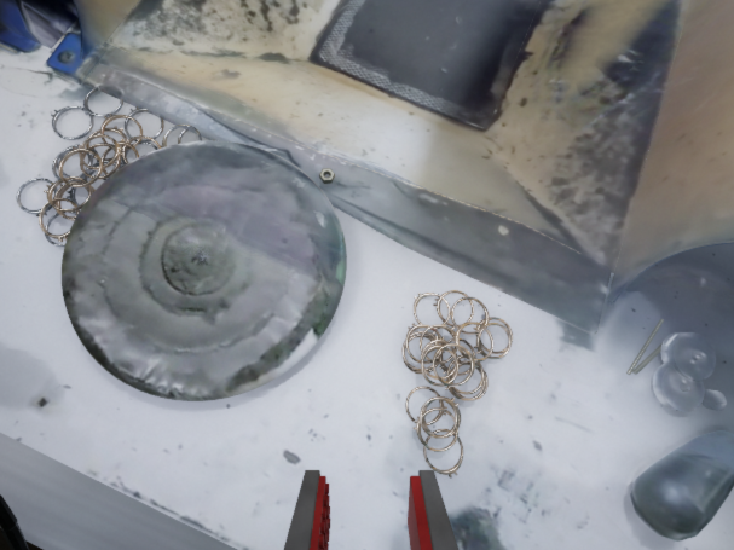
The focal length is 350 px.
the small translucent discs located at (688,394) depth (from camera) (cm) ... 18.3
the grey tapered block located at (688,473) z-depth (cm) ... 15.9
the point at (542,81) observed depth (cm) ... 26.2
